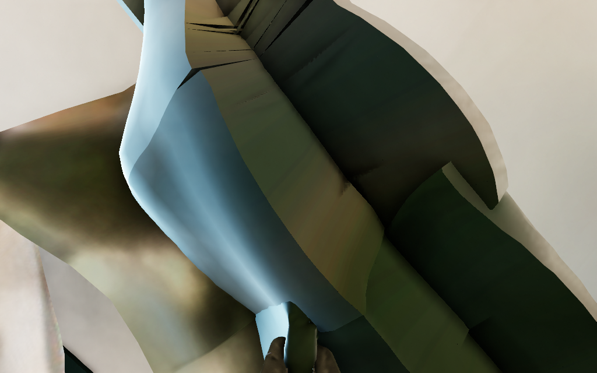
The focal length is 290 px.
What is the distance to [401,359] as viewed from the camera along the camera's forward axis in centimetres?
7.8

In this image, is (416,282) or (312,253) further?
(416,282)

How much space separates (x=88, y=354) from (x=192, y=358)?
0.562 ft

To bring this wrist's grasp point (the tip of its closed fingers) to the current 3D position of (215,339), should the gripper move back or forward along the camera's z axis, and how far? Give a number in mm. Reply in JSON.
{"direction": "forward", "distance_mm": 39}

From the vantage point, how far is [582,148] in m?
0.24

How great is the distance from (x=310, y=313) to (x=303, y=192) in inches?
1.36

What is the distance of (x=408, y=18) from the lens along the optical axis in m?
0.21

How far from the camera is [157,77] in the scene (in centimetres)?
9.7

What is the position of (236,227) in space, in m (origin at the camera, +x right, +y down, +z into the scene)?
(-0.018, 0.012, 0.085)

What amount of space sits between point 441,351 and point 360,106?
0.08 m

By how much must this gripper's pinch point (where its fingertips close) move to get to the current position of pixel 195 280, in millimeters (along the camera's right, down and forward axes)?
(-47, -10, 38)

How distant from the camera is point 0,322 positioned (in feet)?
0.59

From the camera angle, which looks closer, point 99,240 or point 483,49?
point 99,240

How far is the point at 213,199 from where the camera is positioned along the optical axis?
8.9 centimetres

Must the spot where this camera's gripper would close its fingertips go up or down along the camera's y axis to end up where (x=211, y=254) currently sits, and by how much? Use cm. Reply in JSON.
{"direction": "up", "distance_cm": 2.6}

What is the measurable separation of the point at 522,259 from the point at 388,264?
3.8 centimetres

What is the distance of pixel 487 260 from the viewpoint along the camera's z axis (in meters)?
0.09

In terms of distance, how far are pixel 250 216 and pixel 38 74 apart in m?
0.22

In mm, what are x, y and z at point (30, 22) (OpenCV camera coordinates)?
(-179, -110, 193)

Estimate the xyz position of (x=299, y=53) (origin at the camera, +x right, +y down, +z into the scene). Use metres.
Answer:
(0.000, -0.048, 0.105)

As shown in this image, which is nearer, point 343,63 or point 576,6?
point 343,63

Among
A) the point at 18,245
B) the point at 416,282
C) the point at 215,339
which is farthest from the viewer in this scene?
the point at 18,245

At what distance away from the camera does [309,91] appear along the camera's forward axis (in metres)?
0.11

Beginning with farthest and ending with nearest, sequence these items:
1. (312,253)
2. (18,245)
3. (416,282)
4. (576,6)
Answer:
(576,6) > (18,245) > (416,282) > (312,253)

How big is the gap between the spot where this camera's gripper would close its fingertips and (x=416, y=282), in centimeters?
4.6

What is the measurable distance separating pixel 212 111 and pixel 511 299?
4.28 inches

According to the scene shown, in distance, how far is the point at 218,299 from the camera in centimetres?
12.9
